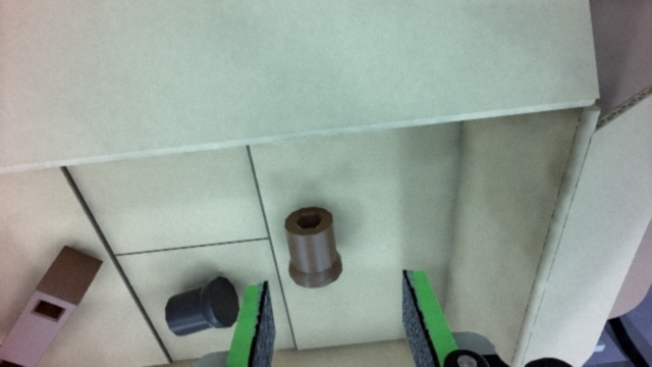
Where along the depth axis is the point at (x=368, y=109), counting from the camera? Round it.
4 in
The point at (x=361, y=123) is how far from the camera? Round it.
5 in
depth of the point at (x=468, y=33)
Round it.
4 in
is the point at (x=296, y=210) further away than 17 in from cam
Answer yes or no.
no
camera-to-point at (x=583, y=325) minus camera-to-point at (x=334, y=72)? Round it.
5 in
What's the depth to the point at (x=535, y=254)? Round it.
6 in
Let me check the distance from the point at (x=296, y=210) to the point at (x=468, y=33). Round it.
6 in
